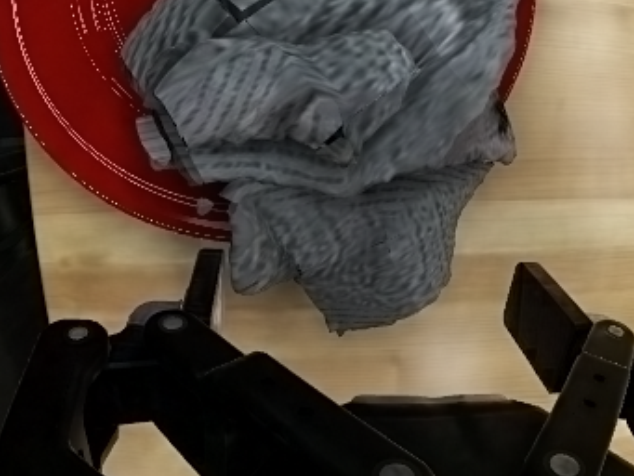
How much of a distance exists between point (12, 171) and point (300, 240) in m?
0.65

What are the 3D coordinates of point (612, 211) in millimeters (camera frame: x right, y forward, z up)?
(162, 273, 14)

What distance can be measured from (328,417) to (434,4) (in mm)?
144

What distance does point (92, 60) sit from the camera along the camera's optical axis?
23.7 cm

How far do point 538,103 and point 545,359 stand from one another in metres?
0.17

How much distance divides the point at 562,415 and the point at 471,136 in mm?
138

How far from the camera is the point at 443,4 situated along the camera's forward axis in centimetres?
17.1

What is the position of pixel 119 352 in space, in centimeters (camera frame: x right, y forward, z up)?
(-3.9, 10.4, -2.3)

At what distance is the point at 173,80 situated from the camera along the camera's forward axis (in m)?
0.18

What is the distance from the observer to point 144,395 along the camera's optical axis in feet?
0.34

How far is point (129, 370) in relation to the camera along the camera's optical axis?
10.2 centimetres

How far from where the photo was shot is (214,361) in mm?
96

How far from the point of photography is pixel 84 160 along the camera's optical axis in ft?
0.78

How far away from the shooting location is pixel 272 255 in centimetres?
20.8

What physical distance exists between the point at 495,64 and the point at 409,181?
58 mm

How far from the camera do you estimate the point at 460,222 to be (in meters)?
0.27

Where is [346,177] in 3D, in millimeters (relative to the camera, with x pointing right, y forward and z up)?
(10, 192, 21)
